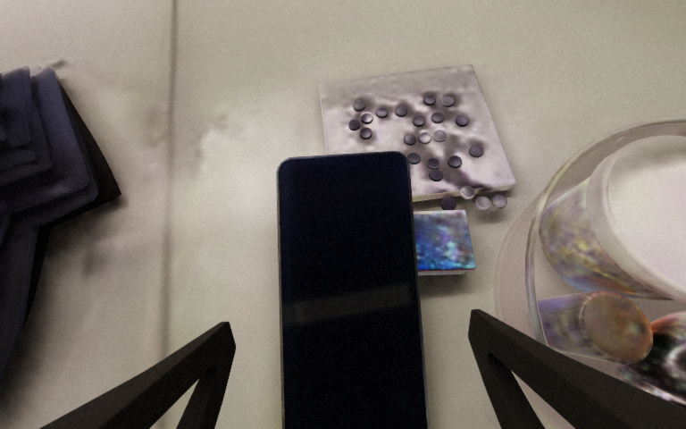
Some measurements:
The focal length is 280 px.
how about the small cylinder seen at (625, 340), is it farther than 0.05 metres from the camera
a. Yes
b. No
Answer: a.
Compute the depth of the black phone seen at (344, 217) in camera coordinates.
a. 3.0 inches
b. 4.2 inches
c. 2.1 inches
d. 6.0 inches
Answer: d.
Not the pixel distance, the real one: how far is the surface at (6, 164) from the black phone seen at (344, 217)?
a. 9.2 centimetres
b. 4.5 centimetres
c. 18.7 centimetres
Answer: c.
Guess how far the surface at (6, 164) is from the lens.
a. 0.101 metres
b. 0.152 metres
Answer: b.
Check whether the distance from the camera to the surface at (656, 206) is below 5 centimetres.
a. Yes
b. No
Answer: b.
